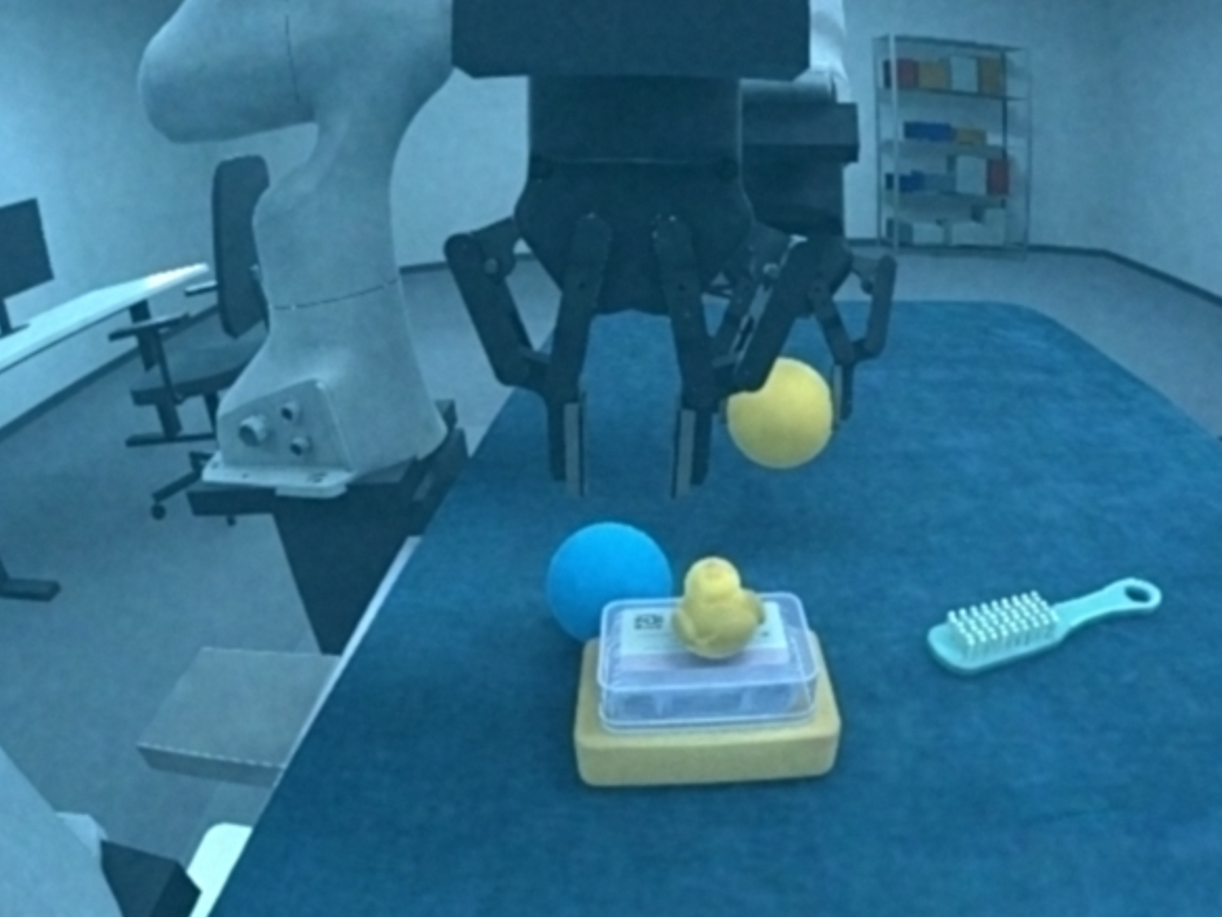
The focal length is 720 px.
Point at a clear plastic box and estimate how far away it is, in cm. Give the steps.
Position in the image: (665, 696)
Endpoints: (597, 668), (816, 658)
Apparent span = sqrt((816 - 597)^2 + (668 - 658)^2) = 219 px
Actual span: about 8.8 cm
Distance from the camera = focal length * actual span / apparent span = 720 * 8.8 / 219 = 28.9 cm
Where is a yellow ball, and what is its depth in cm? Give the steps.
Position in the image: (767, 435)
Endpoints: (741, 450), (826, 384)
Apparent span = sqrt((826 - 741)^2 + (450 - 384)^2) = 108 px
Actual span: about 6.3 cm
Distance from the camera = focal length * actual span / apparent span = 720 * 6.3 / 108 = 42.0 cm
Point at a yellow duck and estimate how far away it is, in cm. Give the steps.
Position in the image: (723, 606)
Endpoints: (685, 583), (746, 645)
Apparent span = sqrt((746 - 685)^2 + (645 - 583)^2) = 87 px
Actual span: about 3.4 cm
Distance from the camera = focal length * actual span / apparent span = 720 * 3.4 / 87 = 28.1 cm
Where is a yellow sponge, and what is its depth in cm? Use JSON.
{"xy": [621, 759], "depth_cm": 27.7}
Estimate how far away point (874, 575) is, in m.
0.400
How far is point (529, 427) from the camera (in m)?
0.647
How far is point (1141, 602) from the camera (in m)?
0.335
